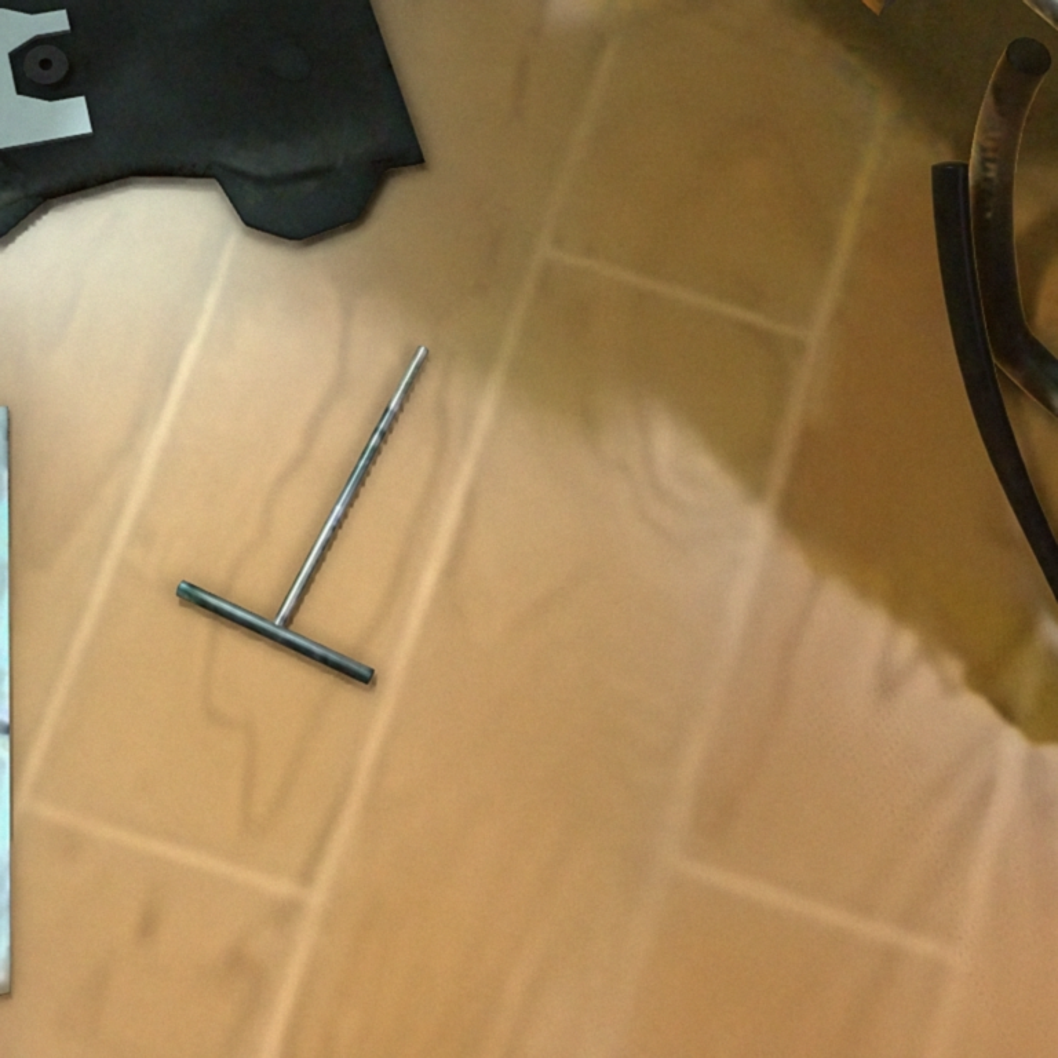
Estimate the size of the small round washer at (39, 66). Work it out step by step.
Real span: about 2.2 cm
Edges: (23, 66), (67, 66)
Apparent span = 67 - 23 = 44 px
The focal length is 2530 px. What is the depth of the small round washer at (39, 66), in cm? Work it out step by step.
Depth = focal length * real span / apparent span = 2530 * 2.2 / 44 = 126.5 cm
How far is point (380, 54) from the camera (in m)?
1.304
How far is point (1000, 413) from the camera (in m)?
1.197
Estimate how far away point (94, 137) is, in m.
1.274
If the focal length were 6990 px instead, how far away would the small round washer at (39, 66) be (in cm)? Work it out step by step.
Depth = focal length * real span / apparent span = 6990 * 2.2 / 44 = 349.5 cm
